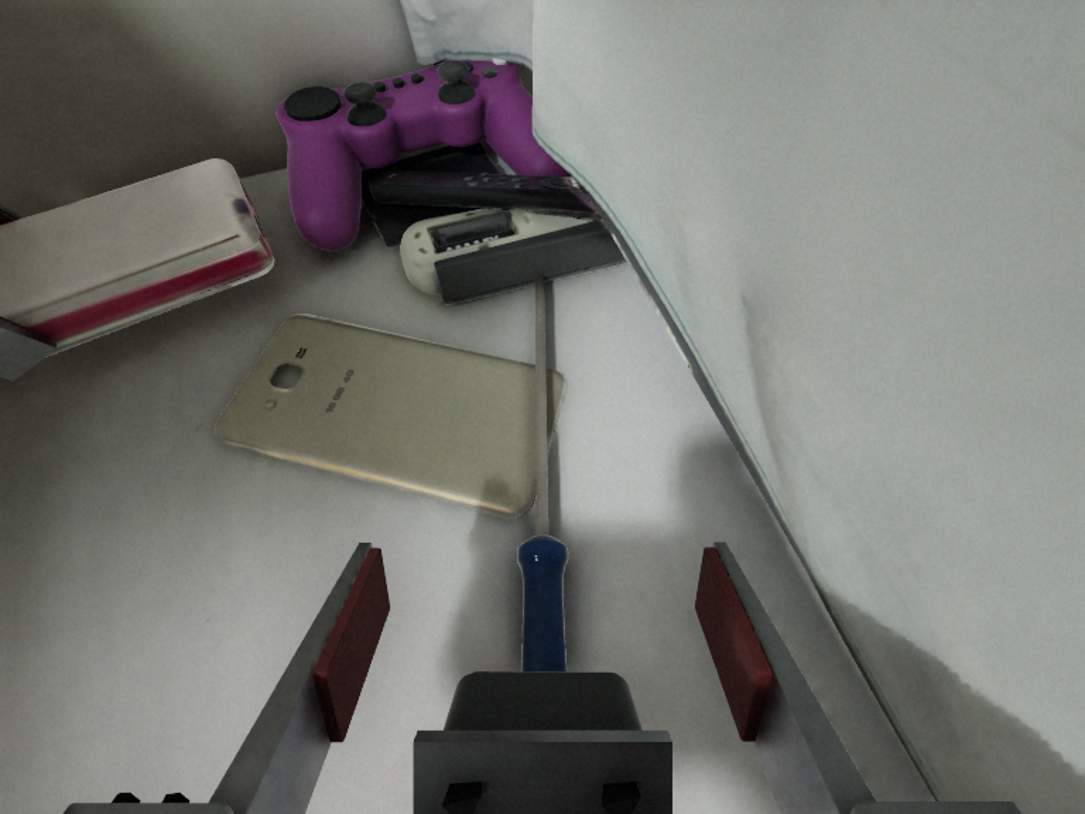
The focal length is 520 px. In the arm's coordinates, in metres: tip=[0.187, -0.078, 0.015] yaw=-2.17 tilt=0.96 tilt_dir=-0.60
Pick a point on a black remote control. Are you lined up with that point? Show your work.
Black remote control: at (503, 184)
Going straight down, the gripper lands at: (542, 600)
Offset right in the picture ≈ -0.020 m
Offset up in the picture ≈ 0.210 m
Picture right, in the arm's axes = (cos(yaw), sin(yaw)) = (cos(-2.17), sin(-2.17)) = (-0.564, -0.826)
Picture up, in the arm's axes = (-sin(yaw), cos(yaw)) = (0.826, -0.564)
Move = offset right * picture right + offset up * picture up = -0.020 * (-0.564, -0.826) + 0.210 * (0.826, -0.564) = (0.185, -0.102) m
Target = tip + move = (0.187, -0.078) + (0.185, -0.102) = (0.372, -0.180) m
Distance to move = sqrt(0.185^2 + (-0.102)^2) = 0.211 m
Lined up (within 0.02 m)? 0.211 >= 0.02, so no
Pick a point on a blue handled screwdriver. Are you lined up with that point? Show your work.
Blue handled screwdriver: at (540, 655)
Going straight down, the gripper lands at: (542, 600)
Offset right in the picture ≈ -0.001 m
Offset up in the picture ≈ -0.018 m
Picture right, in the arm's axes = (cos(yaw), sin(yaw)) = (cos(-2.17), sin(-2.17)) = (-0.564, -0.826)
Picture up, in the arm's axes = (-sin(yaw), cos(yaw)) = (0.826, -0.564)
Move = offset right * picture right + offset up * picture up = -0.001 * (-0.564, -0.826) + (-0.018) * (0.826, -0.564) = (-0.014, 0.011) m
Target = tip + move = (0.187, -0.078) + (-0.014, 0.011) = (0.173, -0.067) m
Distance to move = sqrt((-0.014)^2 + 0.011^2) = 0.018 m
Lined up (within 0.02 m)? 0.018 < 0.02, so yes
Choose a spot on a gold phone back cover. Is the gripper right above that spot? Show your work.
Gold phone back cover: at (394, 402)
Going straight down, the gripper lands at: (542, 600)
Offset right in the picture ≈ -0.068 m
Offset up in the picture ≈ 0.091 m
Picture right, in the arm's axes = (cos(yaw), sin(yaw)) = (cos(-2.17), sin(-2.17)) = (-0.564, -0.826)
Picture up, in the arm's axes = (-sin(yaw), cos(yaw)) = (0.826, -0.564)
Move = offset right * picture right + offset up * picture up = -0.068 * (-0.564, -0.826) + 0.091 * (0.826, -0.564) = (0.114, 0.005) m
Target = tip + move = (0.187, -0.078) + (0.114, 0.005) = (0.301, -0.073) m
Distance to move = sqrt(0.114^2 + 0.005^2) = 0.114 m
Lined up (within 0.02 m)? 0.114 >= 0.02, so no
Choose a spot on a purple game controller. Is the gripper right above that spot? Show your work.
Purple game controller: at (394, 127)
Going straight down, the gripper lands at: (542, 600)
Offset right in the picture ≈ -0.082 m
Offset up in the picture ≈ 0.250 m
Picture right, in the arm's axes = (cos(yaw), sin(yaw)) = (cos(-2.17), sin(-2.17)) = (-0.564, -0.826)
Picture up, in the arm's axes = (-sin(yaw), cos(yaw)) = (0.826, -0.564)
Move = offset right * picture right + offset up * picture up = -0.082 * (-0.564, -0.826) + 0.250 * (0.826, -0.564) = (0.253, -0.073) m
Target = tip + move = (0.187, -0.078) + (0.253, -0.073) = (0.440, -0.151) m
Distance to move = sqrt(0.253^2 + (-0.073)^2) = 0.263 m
Lined up (within 0.02 m)? 0.263 >= 0.02, so no
